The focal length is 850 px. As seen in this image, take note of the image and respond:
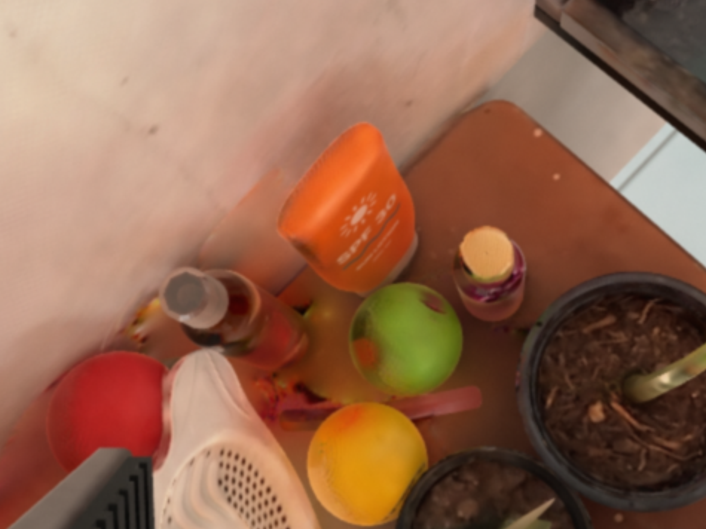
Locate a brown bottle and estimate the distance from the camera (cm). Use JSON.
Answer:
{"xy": [266, 343], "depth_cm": 48.5}

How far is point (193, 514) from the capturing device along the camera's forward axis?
0.434m

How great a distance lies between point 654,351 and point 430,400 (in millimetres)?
139

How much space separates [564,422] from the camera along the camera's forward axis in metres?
0.485

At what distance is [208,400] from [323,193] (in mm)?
127

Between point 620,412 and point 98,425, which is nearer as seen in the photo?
point 98,425

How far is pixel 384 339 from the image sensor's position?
49.3cm

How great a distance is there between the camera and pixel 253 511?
0.480 meters

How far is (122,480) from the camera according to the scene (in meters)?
0.101

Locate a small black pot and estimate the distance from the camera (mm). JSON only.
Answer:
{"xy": [654, 406], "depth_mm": 475}

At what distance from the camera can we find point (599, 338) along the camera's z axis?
48.8cm

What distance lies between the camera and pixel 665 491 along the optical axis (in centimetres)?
45.8

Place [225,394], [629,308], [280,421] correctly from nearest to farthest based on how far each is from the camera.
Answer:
[225,394] < [629,308] < [280,421]

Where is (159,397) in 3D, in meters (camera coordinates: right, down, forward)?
(-0.094, 0.064, 0.416)

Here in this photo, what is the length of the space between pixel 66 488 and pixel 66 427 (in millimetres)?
330

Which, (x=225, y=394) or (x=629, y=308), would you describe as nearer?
(x=225, y=394)

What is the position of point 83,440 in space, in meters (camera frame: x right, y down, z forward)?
(-0.126, 0.082, 0.402)

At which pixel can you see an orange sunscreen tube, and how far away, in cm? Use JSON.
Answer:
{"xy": [347, 231], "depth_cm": 43.1}

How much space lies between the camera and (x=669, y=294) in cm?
47.9

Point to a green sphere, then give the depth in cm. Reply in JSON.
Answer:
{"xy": [418, 351], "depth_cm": 49.0}

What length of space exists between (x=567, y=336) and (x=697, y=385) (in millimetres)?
76
